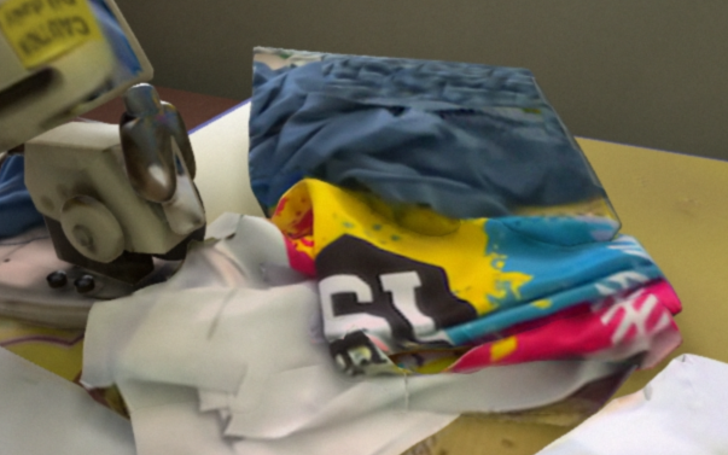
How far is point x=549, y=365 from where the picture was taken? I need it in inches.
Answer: 9.0
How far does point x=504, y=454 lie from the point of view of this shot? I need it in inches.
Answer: 8.3
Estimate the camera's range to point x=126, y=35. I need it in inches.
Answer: 8.2
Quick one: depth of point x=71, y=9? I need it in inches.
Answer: 7.4
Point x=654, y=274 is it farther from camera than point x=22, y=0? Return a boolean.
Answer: True
